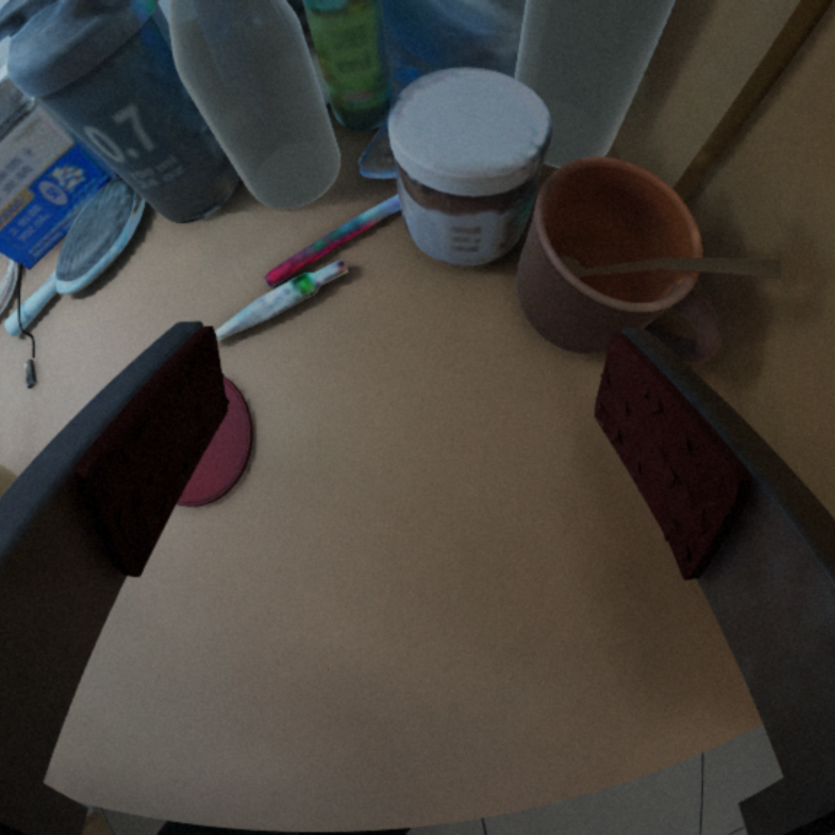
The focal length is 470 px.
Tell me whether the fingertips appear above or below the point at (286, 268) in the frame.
Below
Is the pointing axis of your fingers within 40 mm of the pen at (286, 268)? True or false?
False
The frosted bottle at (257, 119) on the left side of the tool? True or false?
True
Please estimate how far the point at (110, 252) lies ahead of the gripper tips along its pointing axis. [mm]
261 mm
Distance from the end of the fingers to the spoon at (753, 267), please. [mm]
192 mm
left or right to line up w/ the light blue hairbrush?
Left
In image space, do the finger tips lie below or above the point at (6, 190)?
Below
